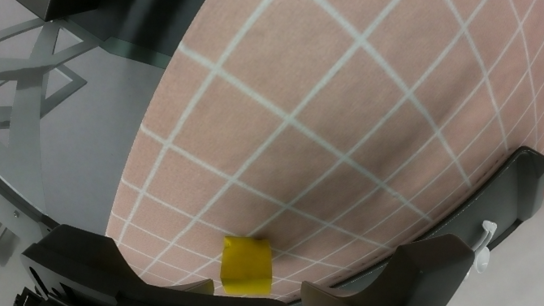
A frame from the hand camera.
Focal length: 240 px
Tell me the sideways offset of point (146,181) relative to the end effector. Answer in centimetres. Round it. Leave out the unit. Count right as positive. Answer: -7
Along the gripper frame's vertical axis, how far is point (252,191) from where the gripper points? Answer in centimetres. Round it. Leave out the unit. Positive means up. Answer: 6
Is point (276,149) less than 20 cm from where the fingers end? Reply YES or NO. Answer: YES
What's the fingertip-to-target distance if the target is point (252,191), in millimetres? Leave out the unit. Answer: 66
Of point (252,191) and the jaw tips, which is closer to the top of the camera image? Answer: point (252,191)
